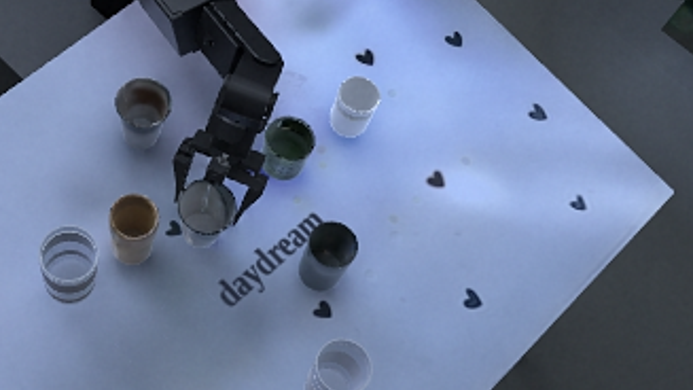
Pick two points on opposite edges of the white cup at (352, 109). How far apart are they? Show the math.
True size ≈ 10.0 cm
Opposite edges: (339, 135), (368, 78)
Size in pixels = sqrt((368 - 339)^2 + (135 - 78)^2) = 64 px
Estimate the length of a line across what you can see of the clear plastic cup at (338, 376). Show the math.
True size ≈ 7.1 cm
Opposite edges: (313, 364), (364, 389)
Size in pixels = sqrt((364 - 313)^2 + (389 - 364)^2) = 57 px
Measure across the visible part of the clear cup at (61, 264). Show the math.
True size ≈ 7.9 cm
Opposite edges: (40, 264), (96, 264)
Size in pixels = 96 - 40 = 56 px
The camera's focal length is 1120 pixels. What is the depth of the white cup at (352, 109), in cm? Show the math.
Depth = focal length * true size / size in pixels = 1120 * 10.0 / 64 = 175.0 cm
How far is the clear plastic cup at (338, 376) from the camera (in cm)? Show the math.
Depth = focal length * true size / size in pixels = 1120 * 7.1 / 57 = 139.5 cm
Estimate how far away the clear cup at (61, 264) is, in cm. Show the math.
Depth = focal length * true size / size in pixels = 1120 * 7.9 / 56 = 158.0 cm
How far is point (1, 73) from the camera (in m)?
2.41
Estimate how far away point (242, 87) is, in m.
1.47
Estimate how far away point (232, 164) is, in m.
1.46
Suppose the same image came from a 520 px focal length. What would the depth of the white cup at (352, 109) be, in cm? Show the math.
Depth = focal length * true size / size in pixels = 520 * 10.0 / 64 = 81.2 cm
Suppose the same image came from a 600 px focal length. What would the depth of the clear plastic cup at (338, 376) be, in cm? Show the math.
Depth = focal length * true size / size in pixels = 600 * 7.1 / 57 = 74.7 cm
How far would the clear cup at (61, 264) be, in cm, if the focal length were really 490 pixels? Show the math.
Depth = focal length * true size / size in pixels = 490 * 7.9 / 56 = 69.1 cm
